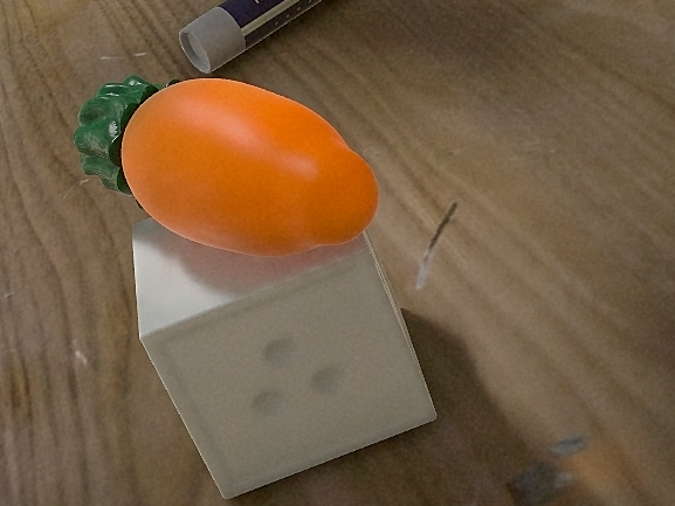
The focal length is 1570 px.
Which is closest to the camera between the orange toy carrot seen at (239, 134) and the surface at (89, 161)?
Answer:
The orange toy carrot seen at (239, 134).
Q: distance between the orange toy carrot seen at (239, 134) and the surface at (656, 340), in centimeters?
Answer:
11.0 cm.
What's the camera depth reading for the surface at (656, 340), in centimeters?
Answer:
36.4 cm.
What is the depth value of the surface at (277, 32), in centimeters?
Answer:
58.6 cm.
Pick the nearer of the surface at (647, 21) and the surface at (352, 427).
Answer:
The surface at (352, 427).
